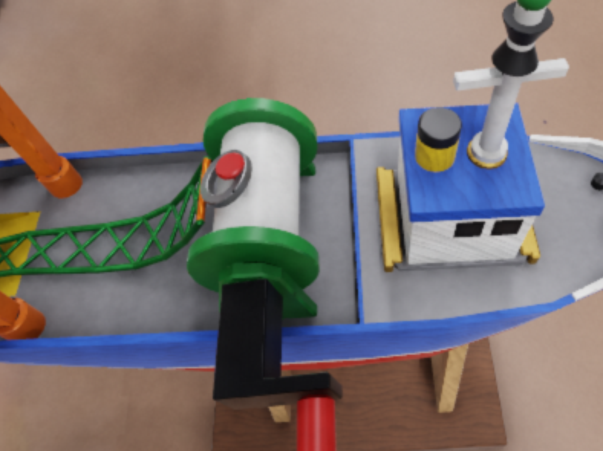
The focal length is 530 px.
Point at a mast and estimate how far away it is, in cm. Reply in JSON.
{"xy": [516, 69], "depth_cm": 17.6}
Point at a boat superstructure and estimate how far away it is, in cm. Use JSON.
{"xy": [435, 156], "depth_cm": 21.2}
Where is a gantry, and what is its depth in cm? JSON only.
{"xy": [17, 121], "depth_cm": 25.2}
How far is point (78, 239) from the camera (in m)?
0.283
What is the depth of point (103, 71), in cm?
62.5
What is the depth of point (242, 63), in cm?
62.4
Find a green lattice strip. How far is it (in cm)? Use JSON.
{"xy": [198, 194], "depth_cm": 24.6}
